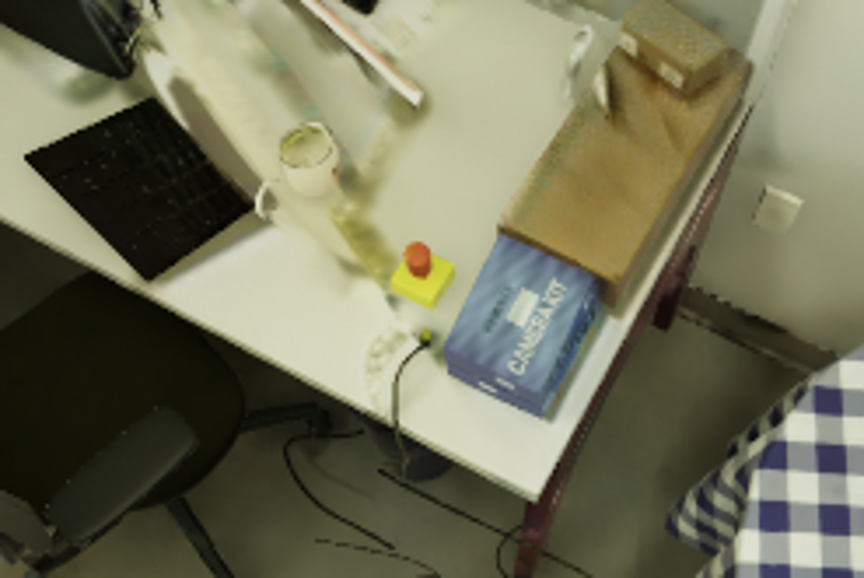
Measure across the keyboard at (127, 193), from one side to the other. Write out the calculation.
True span ≈ 20.2 cm
Opposite edges: (94, 227), (188, 133)
Span in the image = sqrt((188 - 94)^2 + (227 - 133)^2) = 133 px
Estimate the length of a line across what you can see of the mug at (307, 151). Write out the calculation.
True span ≈ 10.4 cm
Opposite edges: (307, 123), (307, 195)
Span in the image = 195 - 123 = 72 px
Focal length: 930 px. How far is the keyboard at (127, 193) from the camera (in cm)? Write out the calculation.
Distance = focal length * true span / span in the image = 930 * 20.2 / 133 = 141.2 cm
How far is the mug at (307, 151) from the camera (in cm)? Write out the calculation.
Distance = focal length * true span / span in the image = 930 * 10.4 / 72 = 134.3 cm
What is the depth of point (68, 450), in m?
1.573
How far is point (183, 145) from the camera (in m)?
1.429
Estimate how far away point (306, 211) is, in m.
1.404
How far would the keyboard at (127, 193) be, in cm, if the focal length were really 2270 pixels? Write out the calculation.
Distance = focal length * true span / span in the image = 2270 * 20.2 / 133 = 344.8 cm
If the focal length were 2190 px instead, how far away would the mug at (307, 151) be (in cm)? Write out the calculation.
Distance = focal length * true span / span in the image = 2190 * 10.4 / 72 = 316.3 cm
